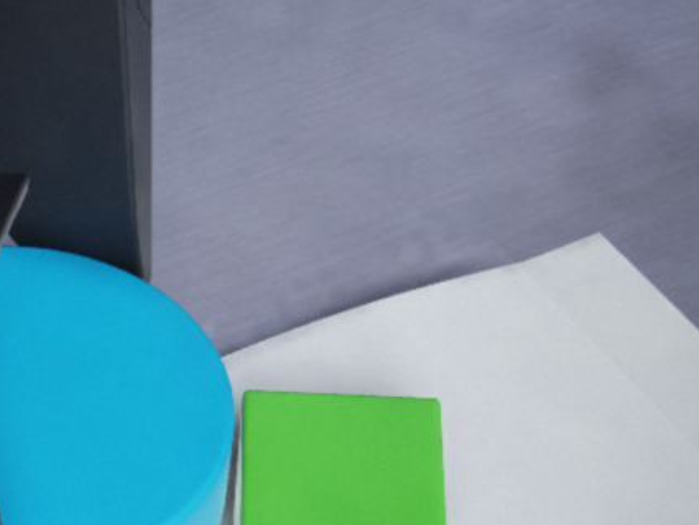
Tell me how far it is between pixel <64, 173> and pixel <494, 438>.
(1) 4.0 inches
(2) 2.2 inches
-> (1)
Tell me how far it is between pixel <166, 193> and pixel <339, 152>.
(1) 2.1 inches
(2) 1.2 inches
(3) 0.4 inches
(4) 0.6 inches
-> (2)
Tell me how far it is between pixel <211, 101> and pixel <380, 410>.
(1) 4.0 inches
(2) 2.0 inches
-> (1)
Along the viewing direction, how far away is pixel <380, 410>?
(1) 16.3 inches
(2) 8.5 inches
-> (1)
